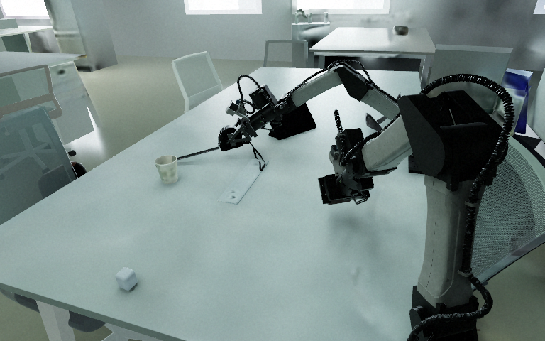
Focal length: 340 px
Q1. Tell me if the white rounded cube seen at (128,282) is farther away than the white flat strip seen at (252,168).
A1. Nope

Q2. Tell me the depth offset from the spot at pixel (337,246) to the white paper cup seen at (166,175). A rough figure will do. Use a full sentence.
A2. The camera's distance to the white paper cup seen at (166,175) is greater than its distance to the spot at pixel (337,246) by 11 inches.

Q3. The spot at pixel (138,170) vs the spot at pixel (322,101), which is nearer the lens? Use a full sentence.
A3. Measured from the camera, the closer of the spot at pixel (138,170) and the spot at pixel (322,101) is the spot at pixel (138,170).

